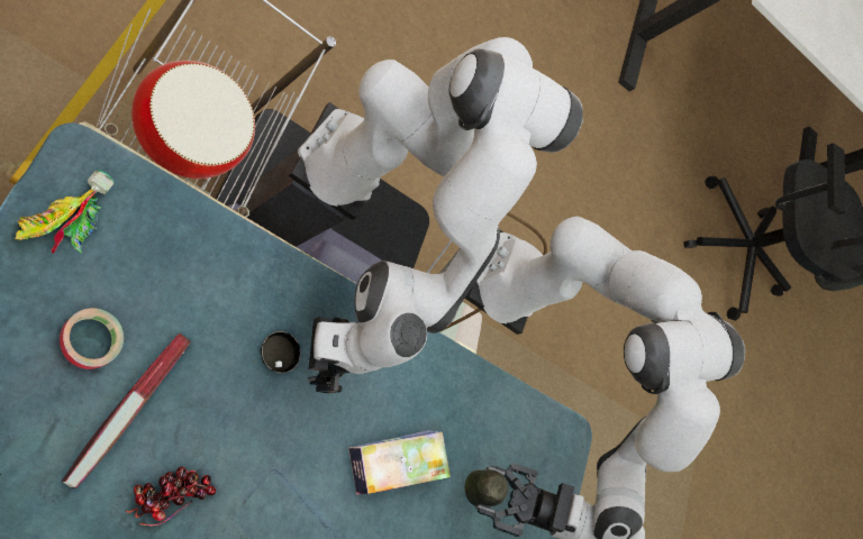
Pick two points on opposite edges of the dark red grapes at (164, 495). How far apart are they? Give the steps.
Physical span ~ 15.4 cm
Edges: (127, 512), (210, 476)
Span in pixels = sqrt((210 - 127)**2 + (512 - 476)**2) = 90 px
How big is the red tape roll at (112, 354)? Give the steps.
Physical span ~ 10.4 cm
Edges: (69, 361), (113, 316)
Span in pixels = sqrt((113 - 69)**2 + (361 - 316)**2) = 63 px
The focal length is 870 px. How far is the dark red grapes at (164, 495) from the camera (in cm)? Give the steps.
Depth = focal length * physical span / span in pixels = 870 * 15.4 / 90 = 148.9 cm
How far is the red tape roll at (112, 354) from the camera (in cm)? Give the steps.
Depth = focal length * physical span / span in pixels = 870 * 10.4 / 63 = 143.6 cm
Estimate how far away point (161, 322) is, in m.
1.607
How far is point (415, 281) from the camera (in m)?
1.470
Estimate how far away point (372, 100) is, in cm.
155.2
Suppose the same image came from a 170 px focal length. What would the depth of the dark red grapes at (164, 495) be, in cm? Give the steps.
Depth = focal length * physical span / span in pixels = 170 * 15.4 / 90 = 29.1 cm
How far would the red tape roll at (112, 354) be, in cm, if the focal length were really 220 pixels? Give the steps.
Depth = focal length * physical span / span in pixels = 220 * 10.4 / 63 = 36.3 cm
